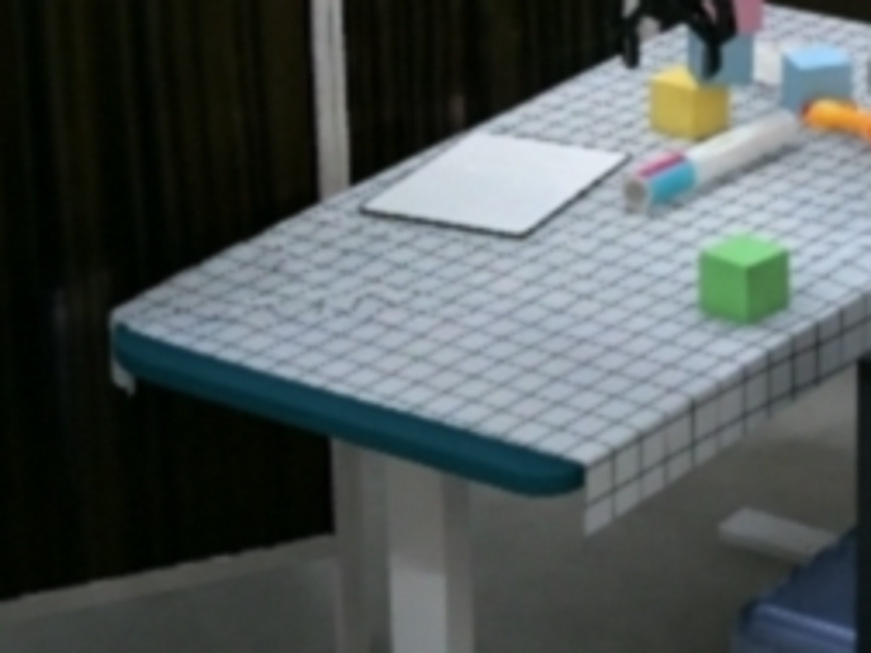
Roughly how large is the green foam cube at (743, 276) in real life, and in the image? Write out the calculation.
True size ≈ 10.3 cm
Edges: (743, 235), (743, 324)
Size in pixels = 324 - 235 = 89 px
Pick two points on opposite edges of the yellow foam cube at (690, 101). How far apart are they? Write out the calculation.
True size ≈ 10.1 cm
Edges: (649, 101), (729, 101)
Size in pixels = 729 - 649 = 80 px
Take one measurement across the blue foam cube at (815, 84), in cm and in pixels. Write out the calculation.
True size ≈ 9.5 cm
Edges: (781, 84), (853, 84)
Size in pixels = 853 - 781 = 72 px
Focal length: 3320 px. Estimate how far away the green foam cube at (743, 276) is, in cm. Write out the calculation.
Distance from the camera = focal length · true size / size in pixels = 3320 · 10.3 / 89 = 384.2 cm
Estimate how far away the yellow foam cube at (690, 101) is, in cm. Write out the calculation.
Distance from the camera = focal length · true size / size in pixels = 3320 · 10.1 / 80 = 419.1 cm
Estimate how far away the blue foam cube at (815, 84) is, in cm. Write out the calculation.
Distance from the camera = focal length · true size / size in pixels = 3320 · 9.5 / 72 = 438.1 cm
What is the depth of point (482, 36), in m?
4.749
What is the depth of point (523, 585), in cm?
460.5
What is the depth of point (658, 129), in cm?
422.1
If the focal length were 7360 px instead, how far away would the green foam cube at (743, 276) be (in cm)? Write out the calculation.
Distance from the camera = focal length · true size / size in pixels = 7360 · 10.3 / 89 = 851.8 cm
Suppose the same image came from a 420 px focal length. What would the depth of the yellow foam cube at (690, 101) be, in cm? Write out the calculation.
Distance from the camera = focal length · true size / size in pixels = 420 · 10.1 / 80 = 53.0 cm
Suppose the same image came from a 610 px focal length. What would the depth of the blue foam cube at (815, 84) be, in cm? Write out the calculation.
Distance from the camera = focal length · true size / size in pixels = 610 · 9.5 / 72 = 80.5 cm
